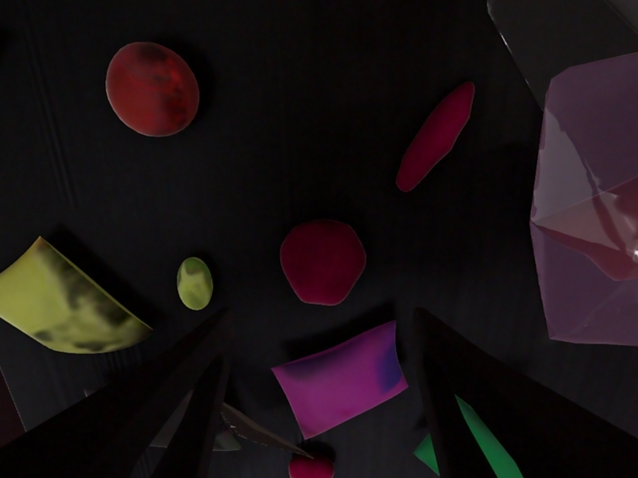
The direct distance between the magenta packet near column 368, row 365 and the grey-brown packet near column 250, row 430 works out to 66 mm.
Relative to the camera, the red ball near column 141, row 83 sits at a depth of 112 mm.
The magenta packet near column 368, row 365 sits 154 mm from the camera.
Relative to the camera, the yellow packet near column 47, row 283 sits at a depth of 146 mm.
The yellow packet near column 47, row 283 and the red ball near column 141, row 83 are 103 mm apart.
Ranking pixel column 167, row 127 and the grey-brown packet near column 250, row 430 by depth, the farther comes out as the grey-brown packet near column 250, row 430.
